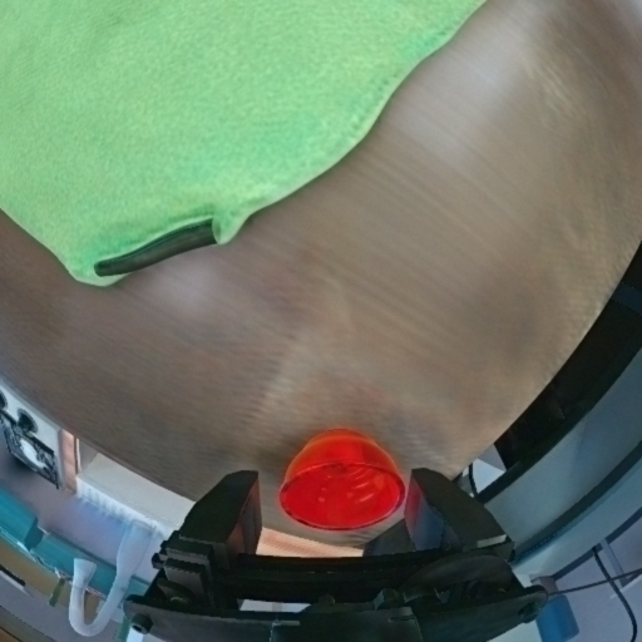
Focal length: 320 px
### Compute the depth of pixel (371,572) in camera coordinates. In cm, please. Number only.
6.2

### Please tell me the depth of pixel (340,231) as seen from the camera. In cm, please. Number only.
9.6

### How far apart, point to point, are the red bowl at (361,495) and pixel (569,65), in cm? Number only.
19.6

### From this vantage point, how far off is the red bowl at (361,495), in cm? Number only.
12.6

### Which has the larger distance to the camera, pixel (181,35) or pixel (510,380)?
pixel (510,380)

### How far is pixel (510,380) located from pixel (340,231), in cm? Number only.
9.4

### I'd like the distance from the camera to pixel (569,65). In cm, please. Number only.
6.5

